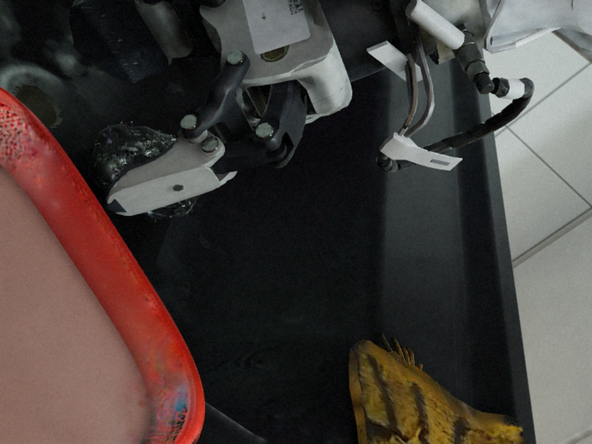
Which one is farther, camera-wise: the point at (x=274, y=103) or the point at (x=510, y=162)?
The farther one is the point at (x=510, y=162).

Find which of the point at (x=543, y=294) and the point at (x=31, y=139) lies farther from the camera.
The point at (x=543, y=294), by depth.

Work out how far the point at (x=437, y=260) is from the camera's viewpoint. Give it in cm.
Close to 53.8 cm.

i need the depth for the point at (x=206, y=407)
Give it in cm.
The depth is 33.6 cm.

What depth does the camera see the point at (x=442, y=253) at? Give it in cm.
I'd estimate 54.8 cm.

